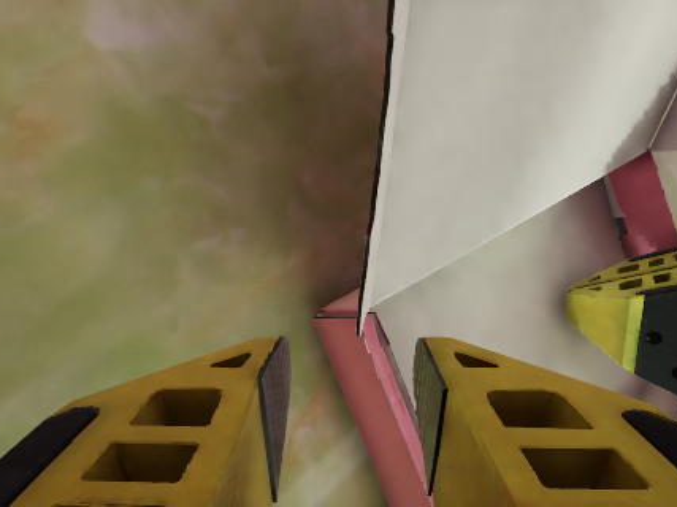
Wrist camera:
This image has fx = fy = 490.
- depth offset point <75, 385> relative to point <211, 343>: -21 mm
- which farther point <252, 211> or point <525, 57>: Point <252, 211>
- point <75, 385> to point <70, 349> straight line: 10 mm
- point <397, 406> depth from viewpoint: 153 mm
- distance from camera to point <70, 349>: 134 mm
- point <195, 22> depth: 163 mm
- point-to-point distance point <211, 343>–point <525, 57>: 125 mm
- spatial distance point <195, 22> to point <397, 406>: 142 mm
